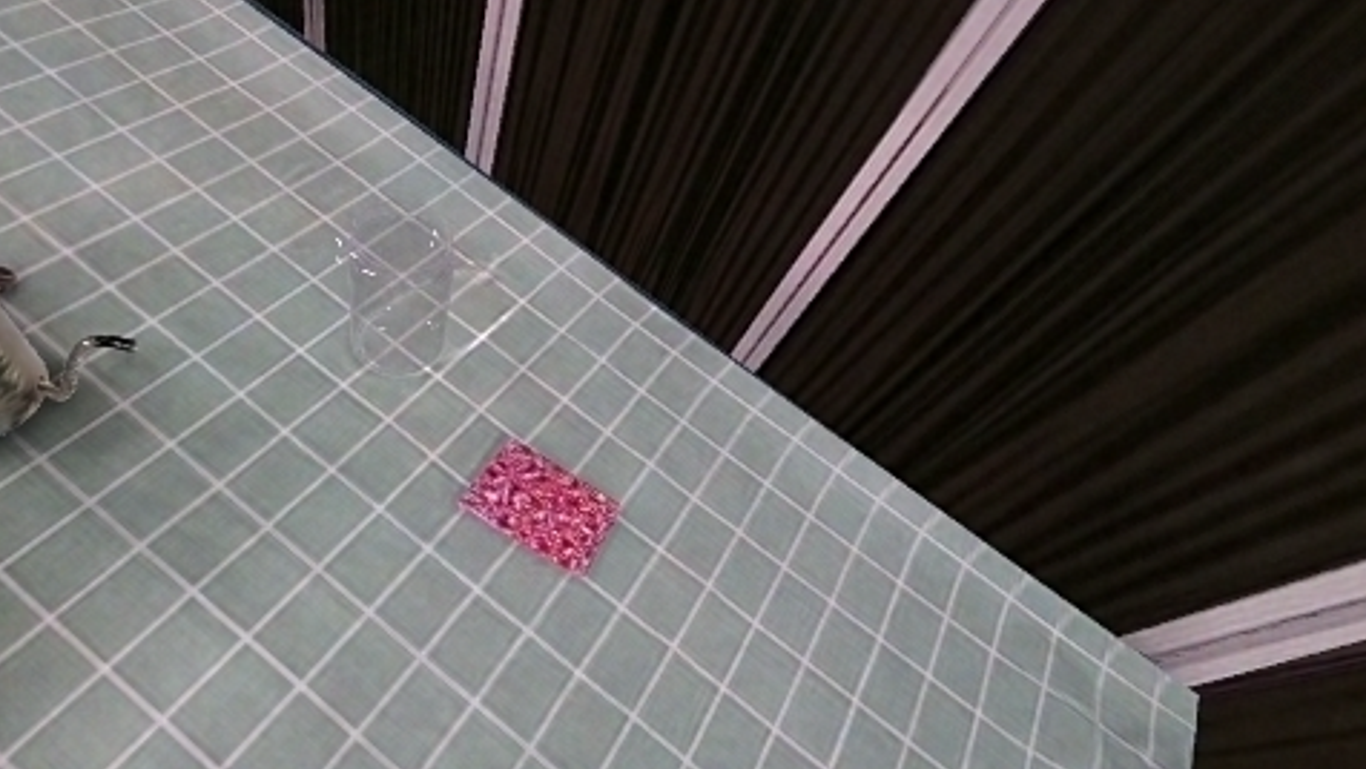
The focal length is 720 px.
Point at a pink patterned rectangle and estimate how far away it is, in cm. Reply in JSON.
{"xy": [566, 500], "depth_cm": 47.4}
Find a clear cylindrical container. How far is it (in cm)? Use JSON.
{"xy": [385, 331], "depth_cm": 44.3}
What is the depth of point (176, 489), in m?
0.410
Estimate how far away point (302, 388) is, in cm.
46.6
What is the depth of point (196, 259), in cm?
49.5
